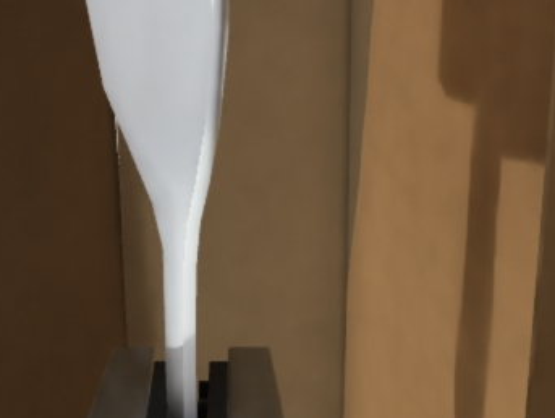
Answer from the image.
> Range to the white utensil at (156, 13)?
0.08 m
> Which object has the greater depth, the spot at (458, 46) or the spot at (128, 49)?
the spot at (458, 46)
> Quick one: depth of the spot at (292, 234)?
0.22 m
